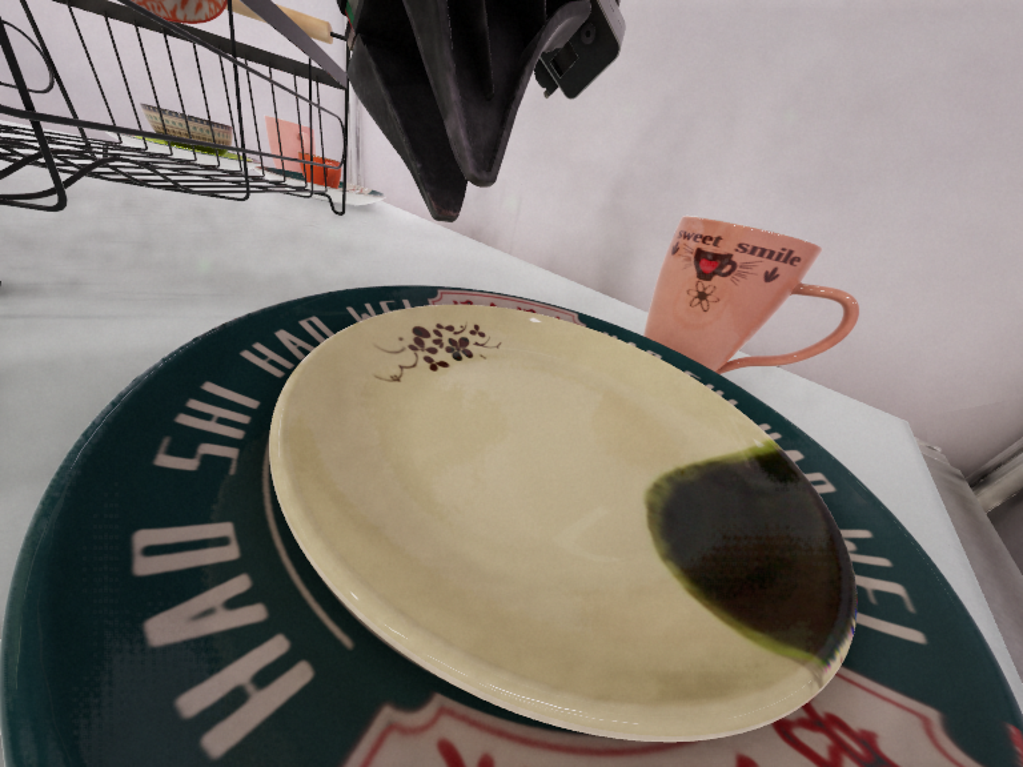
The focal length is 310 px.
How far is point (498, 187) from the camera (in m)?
0.522
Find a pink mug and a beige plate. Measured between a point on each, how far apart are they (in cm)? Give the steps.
Pink mug: pixel (743, 293), depth ≈ 15.7 cm
Beige plate: pixel (581, 573), depth ≈ 6.6 cm
Offset in the image plane ≈ 13.4 cm
Depth offset = 15.7 - 6.6 = 9.1 cm
Total distance = √(offset in the image plane² + depth offset²) = √(13.4² + 9.1²) = 16.2 cm
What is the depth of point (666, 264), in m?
0.184
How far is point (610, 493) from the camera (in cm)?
8.9
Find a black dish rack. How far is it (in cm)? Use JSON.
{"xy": [336, 77], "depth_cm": 34.2}
